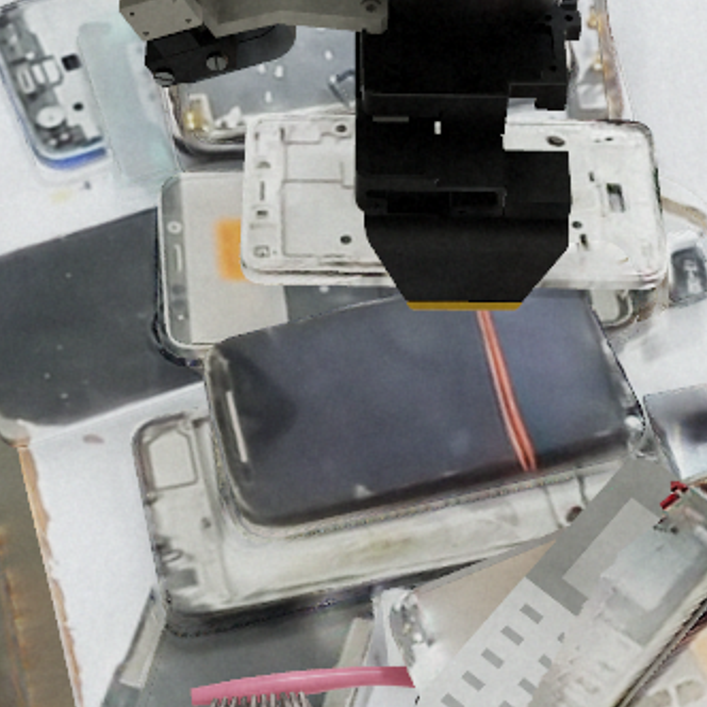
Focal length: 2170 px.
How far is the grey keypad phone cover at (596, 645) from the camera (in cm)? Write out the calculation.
True size ≈ 4.7 cm
Opposite edges: (519, 582), (642, 683)
Size in pixels = √((642 − 519)² + (683 − 582)²) = 159 px
Distance from the camera = focal length × true size ÷ size in pixels = 2170 × 4.7 ÷ 159 = 64.1 cm
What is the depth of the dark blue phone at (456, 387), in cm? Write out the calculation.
True size ≈ 13.3 cm
Opposite edges: (217, 442), (615, 352)
Size in pixels = √((615 − 217)² + (442 − 352)²) = 408 px
Distance from the camera = focal length × true size ÷ size in pixels = 2170 × 13.3 ÷ 408 = 70.7 cm
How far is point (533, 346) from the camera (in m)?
0.714
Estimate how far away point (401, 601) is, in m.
0.649
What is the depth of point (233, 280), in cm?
73.0
